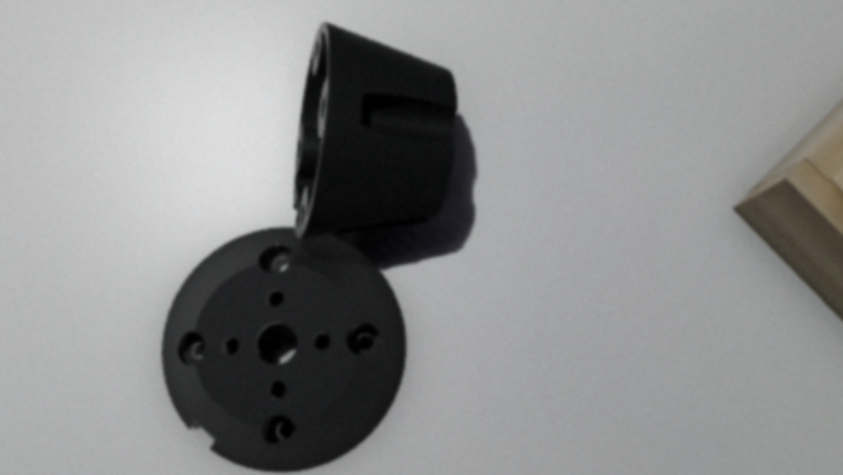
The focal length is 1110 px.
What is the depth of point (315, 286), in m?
0.317
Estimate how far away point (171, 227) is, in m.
0.343
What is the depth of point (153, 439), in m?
0.331
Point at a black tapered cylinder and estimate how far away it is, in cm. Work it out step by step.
Position in the image: (360, 127)
Opposite edges: (367, 229), (386, 45)
Span in pixels = √((386 - 367)² + (229 - 45)²) = 185 px
Physical span ≈ 5.2 cm
Distance = focal length × physical span / span in pixels = 1110 × 5.2 / 185 = 31.2 cm
